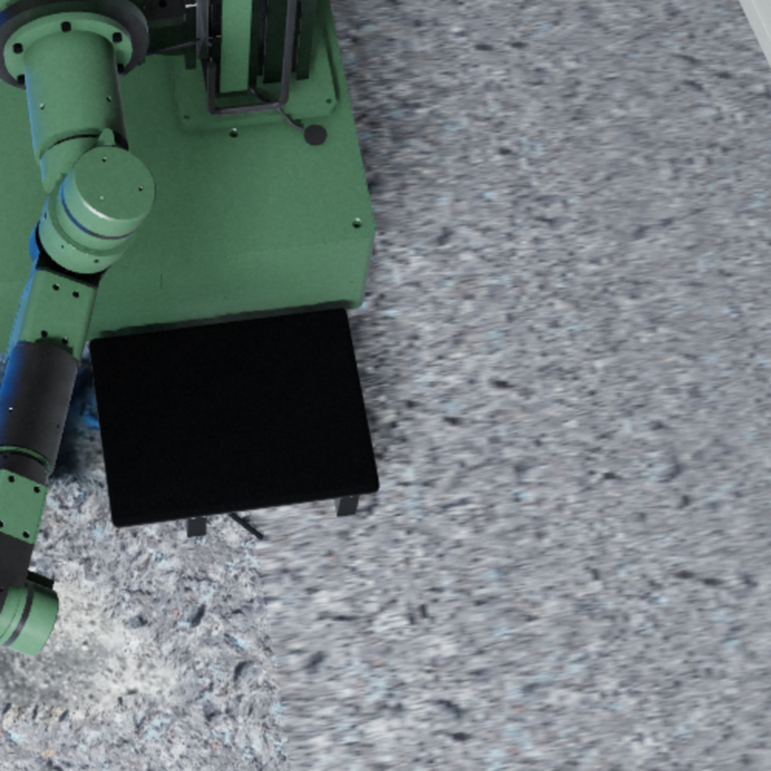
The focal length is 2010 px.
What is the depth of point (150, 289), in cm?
237.9
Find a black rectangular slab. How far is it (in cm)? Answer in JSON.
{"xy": [207, 447], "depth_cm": 237.0}
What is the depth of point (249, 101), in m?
2.404
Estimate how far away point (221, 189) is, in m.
2.368
